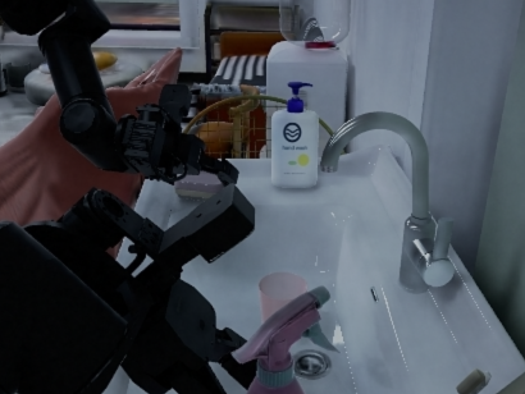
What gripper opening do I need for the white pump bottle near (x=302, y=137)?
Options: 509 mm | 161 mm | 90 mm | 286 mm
90 mm
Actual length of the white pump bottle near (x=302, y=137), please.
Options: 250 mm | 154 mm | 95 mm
154 mm
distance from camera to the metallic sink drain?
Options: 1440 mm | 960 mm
960 mm
